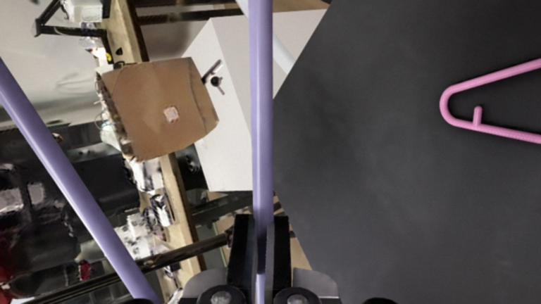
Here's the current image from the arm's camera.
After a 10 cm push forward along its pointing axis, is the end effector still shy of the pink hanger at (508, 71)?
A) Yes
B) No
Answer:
A
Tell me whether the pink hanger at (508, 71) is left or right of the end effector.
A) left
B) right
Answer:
B
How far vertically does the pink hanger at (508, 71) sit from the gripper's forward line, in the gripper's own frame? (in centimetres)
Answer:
1.1 cm up
